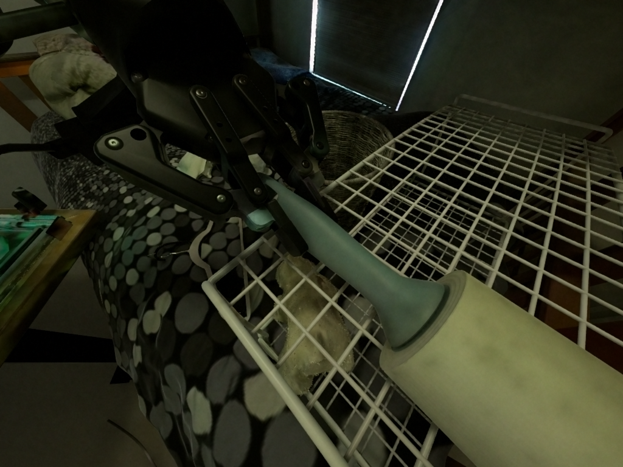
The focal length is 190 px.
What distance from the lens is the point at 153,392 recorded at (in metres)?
0.46

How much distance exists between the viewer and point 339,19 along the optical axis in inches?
44.20

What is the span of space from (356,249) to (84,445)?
153.9 cm

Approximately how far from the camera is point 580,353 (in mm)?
63

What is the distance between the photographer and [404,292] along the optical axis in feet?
0.29

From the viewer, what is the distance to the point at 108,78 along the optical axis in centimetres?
78.6

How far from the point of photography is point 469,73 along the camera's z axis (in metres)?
0.91

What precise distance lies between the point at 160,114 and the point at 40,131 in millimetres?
1469

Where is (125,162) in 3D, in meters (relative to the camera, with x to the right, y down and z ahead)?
(-0.082, -0.032, 0.082)

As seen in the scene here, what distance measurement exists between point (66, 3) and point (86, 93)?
3.621ft

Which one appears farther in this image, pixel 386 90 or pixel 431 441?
pixel 386 90

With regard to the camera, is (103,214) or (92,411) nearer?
(103,214)

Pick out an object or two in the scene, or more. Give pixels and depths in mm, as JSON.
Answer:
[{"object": "white wire shelf rack", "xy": [325, 415], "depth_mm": 222}, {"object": "white hanger", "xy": [194, 252], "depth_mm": 504}, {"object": "wicker basket", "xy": [382, 129], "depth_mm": 438}]

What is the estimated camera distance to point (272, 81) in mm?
124

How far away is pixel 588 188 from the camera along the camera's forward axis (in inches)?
8.41

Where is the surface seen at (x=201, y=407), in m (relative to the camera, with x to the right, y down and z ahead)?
(-0.214, 0.338, 0.363)

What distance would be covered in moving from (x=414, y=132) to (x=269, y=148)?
2.633ft

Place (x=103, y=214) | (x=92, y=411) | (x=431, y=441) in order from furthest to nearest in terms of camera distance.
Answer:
(x=92, y=411), (x=103, y=214), (x=431, y=441)
